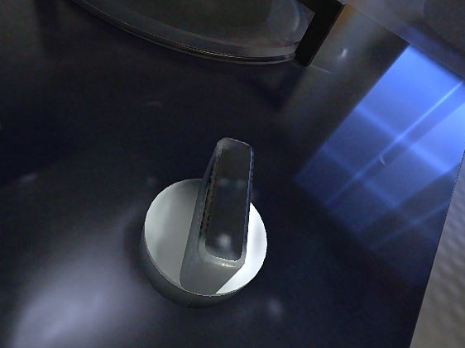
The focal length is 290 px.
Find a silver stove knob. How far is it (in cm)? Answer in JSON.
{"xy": [207, 250], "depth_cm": 5.9}
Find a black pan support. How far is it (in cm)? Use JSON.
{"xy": [326, 11], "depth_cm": 16.5}
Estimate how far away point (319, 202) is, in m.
0.125
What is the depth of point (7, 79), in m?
0.113
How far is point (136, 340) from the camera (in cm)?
7.6
